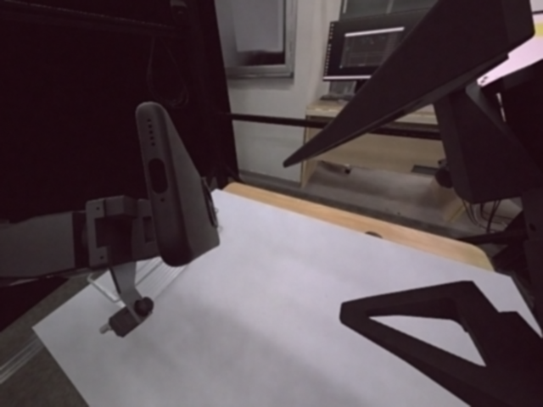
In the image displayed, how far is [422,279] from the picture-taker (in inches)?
14.17

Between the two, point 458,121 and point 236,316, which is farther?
point 236,316

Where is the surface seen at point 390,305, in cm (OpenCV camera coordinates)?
(7.2, 6.2, 10.4)

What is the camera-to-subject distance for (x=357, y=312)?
10.6 cm

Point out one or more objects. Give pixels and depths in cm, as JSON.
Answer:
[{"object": "black phone case", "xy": [186, 217], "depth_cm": 7.6}]

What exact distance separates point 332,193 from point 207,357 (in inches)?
61.95

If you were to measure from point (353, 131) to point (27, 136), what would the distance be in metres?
1.255

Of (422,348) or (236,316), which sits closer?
(422,348)

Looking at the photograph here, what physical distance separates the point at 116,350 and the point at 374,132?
3.950 ft

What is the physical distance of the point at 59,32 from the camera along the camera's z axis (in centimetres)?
70.2

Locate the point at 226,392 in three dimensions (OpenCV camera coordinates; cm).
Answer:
(-6.4, 27.0, 24.4)

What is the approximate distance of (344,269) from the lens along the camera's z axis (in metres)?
0.383

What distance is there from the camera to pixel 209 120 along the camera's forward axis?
127.5 cm

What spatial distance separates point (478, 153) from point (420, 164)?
4.917 feet

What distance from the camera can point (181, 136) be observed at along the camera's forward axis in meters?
1.377

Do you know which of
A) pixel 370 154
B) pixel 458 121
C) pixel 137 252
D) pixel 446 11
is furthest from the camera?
pixel 370 154

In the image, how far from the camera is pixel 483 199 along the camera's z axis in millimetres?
77

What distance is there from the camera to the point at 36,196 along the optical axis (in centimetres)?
79.9
